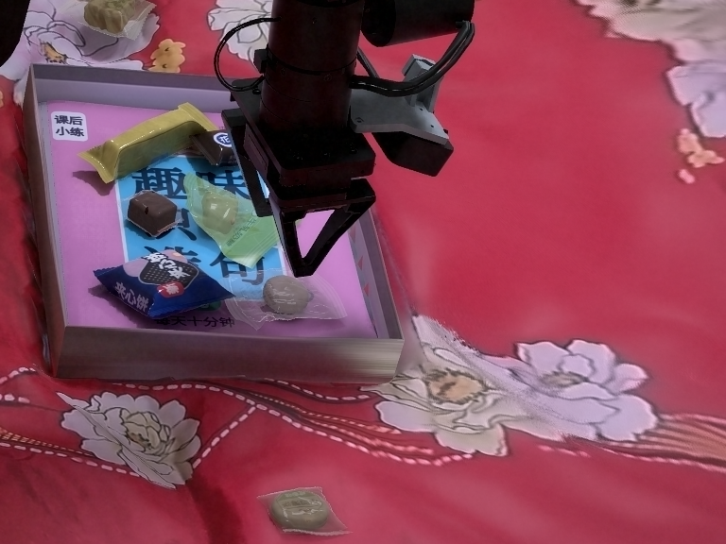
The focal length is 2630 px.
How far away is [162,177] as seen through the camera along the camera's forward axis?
1.895m

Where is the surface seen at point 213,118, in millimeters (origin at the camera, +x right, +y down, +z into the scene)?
(-112, -115, 1966)

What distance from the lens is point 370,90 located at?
1657 mm

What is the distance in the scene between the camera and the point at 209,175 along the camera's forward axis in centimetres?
190.6

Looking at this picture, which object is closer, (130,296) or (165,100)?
(130,296)

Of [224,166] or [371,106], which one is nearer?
[371,106]

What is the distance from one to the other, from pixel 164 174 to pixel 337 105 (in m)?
0.267

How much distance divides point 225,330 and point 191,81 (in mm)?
268

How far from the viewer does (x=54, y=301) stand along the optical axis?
1.734m

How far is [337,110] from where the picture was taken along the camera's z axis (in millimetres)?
1668

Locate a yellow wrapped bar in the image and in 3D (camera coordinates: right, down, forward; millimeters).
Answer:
[138, 147], at (-160, -89, 1882)

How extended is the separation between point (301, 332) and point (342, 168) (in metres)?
0.155

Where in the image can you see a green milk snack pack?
(238,231)

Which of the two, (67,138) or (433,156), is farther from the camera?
(67,138)

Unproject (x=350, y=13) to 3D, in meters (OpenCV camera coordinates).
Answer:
(-0.008, -0.159, 1.623)

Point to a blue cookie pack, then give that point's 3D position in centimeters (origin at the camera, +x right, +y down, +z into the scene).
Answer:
(169, 283), at (-12.9, 0.8, 175.4)

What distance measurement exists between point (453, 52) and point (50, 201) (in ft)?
1.042

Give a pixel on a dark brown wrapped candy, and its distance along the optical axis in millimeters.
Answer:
(150, 206), 1832 millimeters

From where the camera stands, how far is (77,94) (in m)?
1.947

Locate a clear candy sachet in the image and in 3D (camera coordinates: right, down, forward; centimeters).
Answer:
[308,296], at (-3.7, 1.6, 178.6)

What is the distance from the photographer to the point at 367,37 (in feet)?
5.521

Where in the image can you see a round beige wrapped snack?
(300,518)

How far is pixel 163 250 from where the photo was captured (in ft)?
5.873
